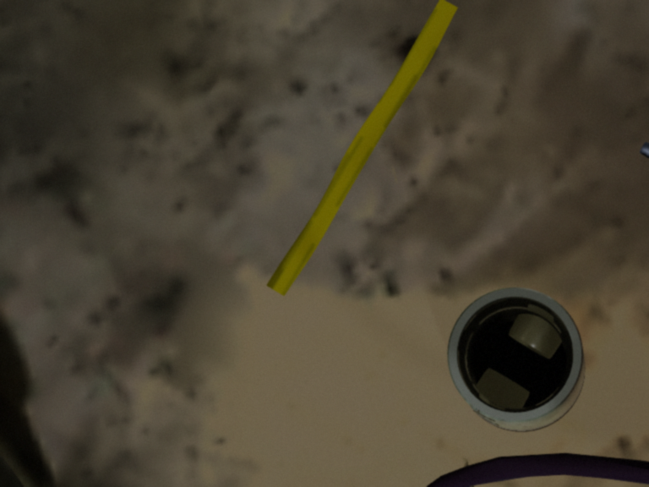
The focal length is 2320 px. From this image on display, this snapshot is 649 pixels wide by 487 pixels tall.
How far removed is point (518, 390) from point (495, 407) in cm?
1.3

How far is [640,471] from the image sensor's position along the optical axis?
2.046 ft

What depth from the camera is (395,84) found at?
1123 millimetres

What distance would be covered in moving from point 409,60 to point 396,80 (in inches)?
0.46

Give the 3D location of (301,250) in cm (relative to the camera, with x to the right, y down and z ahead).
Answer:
(-1.1, 0.3, 111.7)

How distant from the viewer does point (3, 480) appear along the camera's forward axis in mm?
1063

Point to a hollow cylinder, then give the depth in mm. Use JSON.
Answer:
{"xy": [506, 362], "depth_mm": 1093}

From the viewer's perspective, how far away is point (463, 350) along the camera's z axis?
1046 millimetres

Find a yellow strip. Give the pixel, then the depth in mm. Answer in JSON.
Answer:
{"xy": [327, 204], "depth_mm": 1119}

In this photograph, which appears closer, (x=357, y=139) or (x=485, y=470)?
(x=485, y=470)

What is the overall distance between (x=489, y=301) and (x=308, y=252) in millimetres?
119

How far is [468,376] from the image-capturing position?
1.046 meters

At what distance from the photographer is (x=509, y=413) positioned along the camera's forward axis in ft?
3.359

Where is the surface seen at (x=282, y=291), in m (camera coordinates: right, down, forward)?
(-0.020, 0.023, 1.116)

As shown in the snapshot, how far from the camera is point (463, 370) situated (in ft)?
3.425

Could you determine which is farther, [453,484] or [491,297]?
[491,297]

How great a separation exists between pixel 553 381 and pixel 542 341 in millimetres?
35

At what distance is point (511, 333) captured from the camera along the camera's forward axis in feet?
3.501

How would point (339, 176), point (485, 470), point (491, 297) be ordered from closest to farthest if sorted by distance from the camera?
1. point (485, 470)
2. point (491, 297)
3. point (339, 176)
